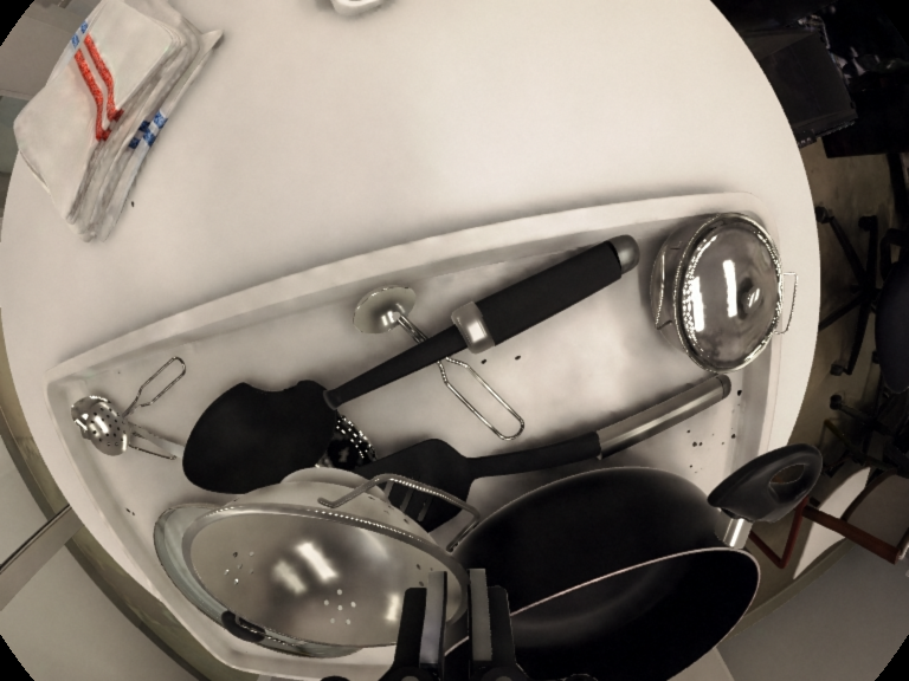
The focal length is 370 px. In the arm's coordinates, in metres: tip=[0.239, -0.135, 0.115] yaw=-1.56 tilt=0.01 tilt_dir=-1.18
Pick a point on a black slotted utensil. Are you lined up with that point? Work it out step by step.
Black slotted utensil: pixel (457, 473)
Spot straight below the gripper: (453, 419)
Error right in the picture ≈ 0.003 m
Error up in the picture ≈ -0.040 m
Picture right, in the arm's axes = (cos(yaw), sin(yaw)) = (cos(-1.56), sin(-1.56)) = (0.011, -1.000)
Picture up, in the arm's axes = (-sin(yaw), cos(yaw)) = (1.000, 0.011)
Move = error right × picture right + error up × picture up = 0.003 × (0.011, -1.000) + (-0.040) × (1.000, 0.011) = (-0.040, -0.003) m
Goal = tip + move = (0.239, -0.135) + (-0.040, -0.003) = (0.199, -0.138) m
Distance to move = √((-0.040)² + (-0.003)²) = 0.040 m
Lined up (within 0.02 m)? 0.040 ≥ 0.02, so no
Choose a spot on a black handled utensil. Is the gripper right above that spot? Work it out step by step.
Black handled utensil: pixel (271, 435)
Spot straight below the gripper: (453, 419)
Error right in the picture ≈ -0.123 m
Error up in the picture ≈ -0.012 m
Picture right, in the arm's axes = (cos(yaw), sin(yaw)) = (cos(-1.56), sin(-1.56)) = (0.011, -1.000)
Picture up, in the arm's axes = (-sin(yaw), cos(yaw)) = (1.000, 0.011)
Move = error right × picture right + error up × picture up = -0.123 × (0.011, -1.000) + (-0.012) × (1.000, 0.011) = (-0.013, 0.123) m
Goal = tip + move = (0.239, -0.135) + (-0.013, 0.123) = (0.226, -0.012) m
Distance to move = √((-0.013)² + 0.123²) = 0.124 m
Lined up (within 0.02 m)? 0.124 ≥ 0.02, so no
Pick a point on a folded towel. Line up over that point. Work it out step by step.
Folded towel: pixel (133, 66)
Spot straight below the gripper: (453, 419)
Error right in the picture ≈ -0.205 m
Error up in the picture ≈ 0.245 m
Picture right, in the arm's axes = (cos(yaw), sin(yaw)) = (cos(-1.56), sin(-1.56)) = (0.011, -1.000)
Picture up, in the arm's axes = (-sin(yaw), cos(yaw)) = (1.000, 0.011)
Move = error right × picture right + error up × picture up = -0.205 × (0.011, -1.000) + 0.245 × (1.000, 0.011) = (0.243, 0.208) m
Goal = tip + move = (0.239, -0.135) + (0.243, 0.208) = (0.482, 0.073) m
Distance to move = √(0.243² + 0.208²) = 0.320 m
Lined up to begin with (within 0.02 m)? 0.320 ≥ 0.02, so no
